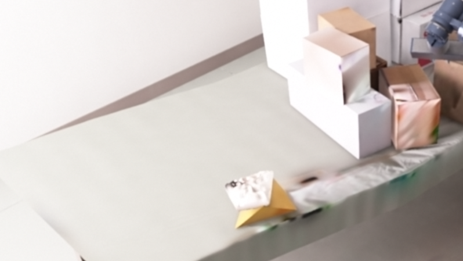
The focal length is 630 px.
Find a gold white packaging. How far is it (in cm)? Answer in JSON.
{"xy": [274, 200], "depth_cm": 172.2}
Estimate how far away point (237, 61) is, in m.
3.67
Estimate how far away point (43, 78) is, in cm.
290.8
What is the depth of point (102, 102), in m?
3.18
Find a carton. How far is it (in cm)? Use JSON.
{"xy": [404, 89], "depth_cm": 193.9}
